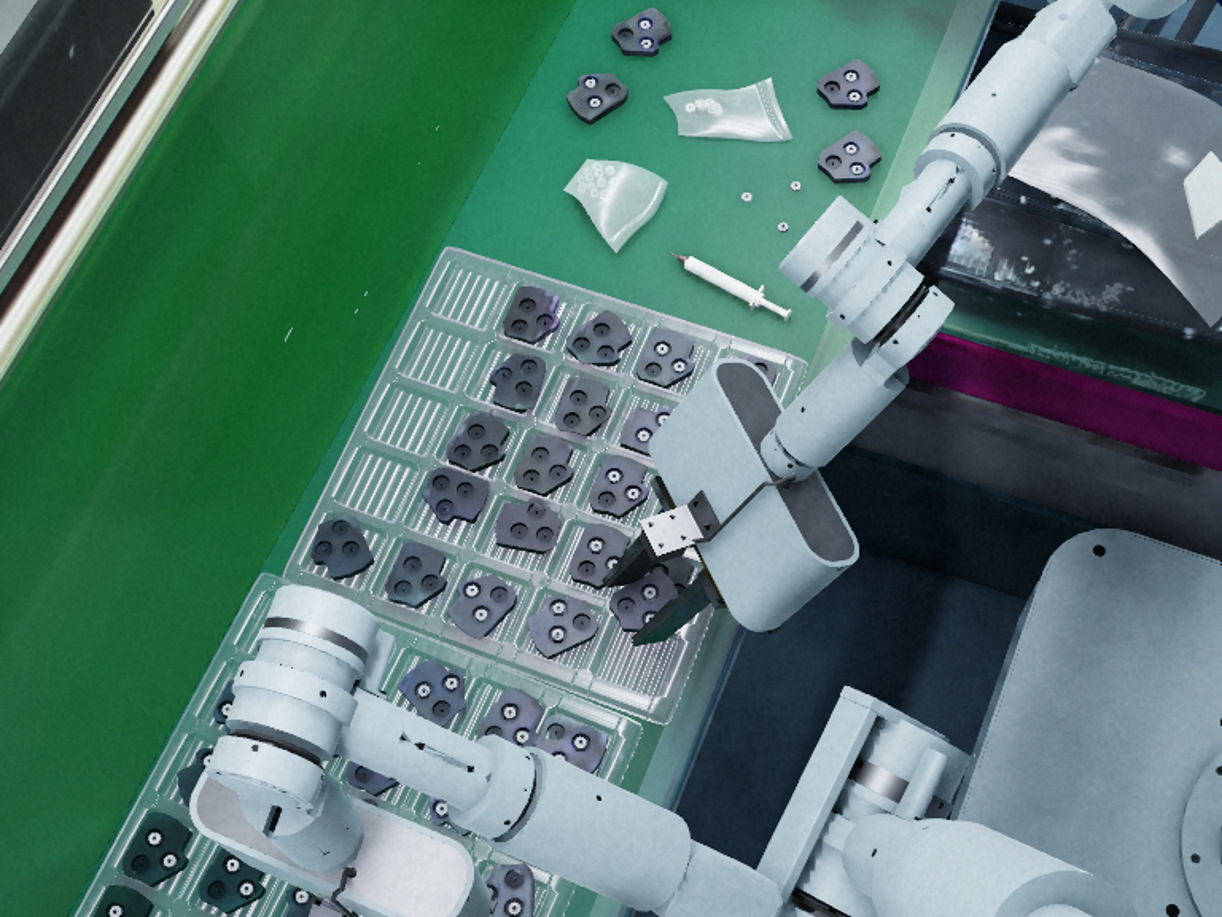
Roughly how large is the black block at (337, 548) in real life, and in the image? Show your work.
Real size ≈ 4.0 cm
Endpoints: (313, 560), (364, 537)
Apparent size = √((364 - 313)² + (560 - 537)²) = 56 px
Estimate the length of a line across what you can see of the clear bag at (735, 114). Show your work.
Real size ≈ 8.4 cm
Endpoints: (678, 124), (779, 108)
Apparent size = √((779 - 678)² + (124 - 108)²) = 102 px
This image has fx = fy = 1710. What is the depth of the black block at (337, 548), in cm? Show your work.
Depth = focal length × real size / apparent size = 1710 × 4.0 / 56 = 122.1 cm
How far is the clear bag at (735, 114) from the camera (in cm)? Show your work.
Depth = focal length × real size / apparent size = 1710 × 8.4 / 102 = 140.8 cm
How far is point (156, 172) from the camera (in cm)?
142.0
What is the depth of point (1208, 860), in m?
1.54
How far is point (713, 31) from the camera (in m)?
1.45
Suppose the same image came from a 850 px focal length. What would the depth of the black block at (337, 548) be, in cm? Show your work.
Depth = focal length × real size / apparent size = 850 × 4.0 / 56 = 60.7 cm
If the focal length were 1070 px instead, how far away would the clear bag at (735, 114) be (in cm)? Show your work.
Depth = focal length × real size / apparent size = 1070 × 8.4 / 102 = 88.1 cm
